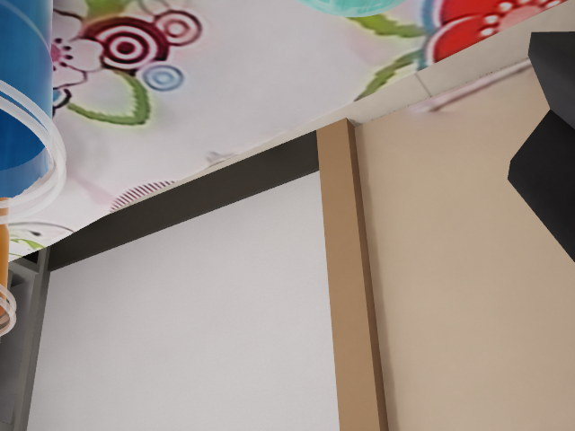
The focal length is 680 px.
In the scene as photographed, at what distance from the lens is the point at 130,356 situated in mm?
1540

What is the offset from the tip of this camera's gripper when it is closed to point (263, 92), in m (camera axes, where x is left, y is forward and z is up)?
(0.005, 0.191, 0.033)

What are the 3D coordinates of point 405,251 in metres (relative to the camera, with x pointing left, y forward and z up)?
(-0.224, 1.300, -0.069)

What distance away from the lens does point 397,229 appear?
4.366ft

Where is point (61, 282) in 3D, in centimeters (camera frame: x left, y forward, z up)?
(59.0, 178.8, -17.5)

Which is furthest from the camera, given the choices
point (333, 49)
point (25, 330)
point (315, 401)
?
point (25, 330)

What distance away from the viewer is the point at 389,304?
1.271 metres

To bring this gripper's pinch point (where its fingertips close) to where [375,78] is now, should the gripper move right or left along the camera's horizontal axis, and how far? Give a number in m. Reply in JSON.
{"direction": "right", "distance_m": 0.044}

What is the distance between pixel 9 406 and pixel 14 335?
0.632 feet

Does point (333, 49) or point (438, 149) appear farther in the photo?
point (438, 149)

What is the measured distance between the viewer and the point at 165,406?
4.671 ft

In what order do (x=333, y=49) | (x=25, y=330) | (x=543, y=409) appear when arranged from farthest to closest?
1. (x=25, y=330)
2. (x=543, y=409)
3. (x=333, y=49)

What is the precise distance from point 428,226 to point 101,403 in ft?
2.701

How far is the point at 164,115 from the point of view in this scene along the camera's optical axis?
307mm

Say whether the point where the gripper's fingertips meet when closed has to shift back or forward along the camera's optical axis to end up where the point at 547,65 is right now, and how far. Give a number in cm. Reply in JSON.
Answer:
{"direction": "back", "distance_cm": 1.9}

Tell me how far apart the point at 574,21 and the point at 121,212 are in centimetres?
113.0

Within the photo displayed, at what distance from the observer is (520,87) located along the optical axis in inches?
51.81

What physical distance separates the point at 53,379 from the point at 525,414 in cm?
110.3

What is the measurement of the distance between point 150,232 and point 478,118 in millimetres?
814

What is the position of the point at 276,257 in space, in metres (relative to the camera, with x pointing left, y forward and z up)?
(0.024, 1.433, -0.087)

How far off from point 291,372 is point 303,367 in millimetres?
26

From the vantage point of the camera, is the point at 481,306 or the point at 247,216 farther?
the point at 247,216

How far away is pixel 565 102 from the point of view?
0.284 feet

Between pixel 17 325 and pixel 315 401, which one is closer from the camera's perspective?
pixel 315 401

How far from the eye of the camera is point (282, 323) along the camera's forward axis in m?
1.352

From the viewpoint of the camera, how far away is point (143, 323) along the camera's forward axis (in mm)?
1561

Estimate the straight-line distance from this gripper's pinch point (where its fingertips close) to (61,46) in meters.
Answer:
0.189
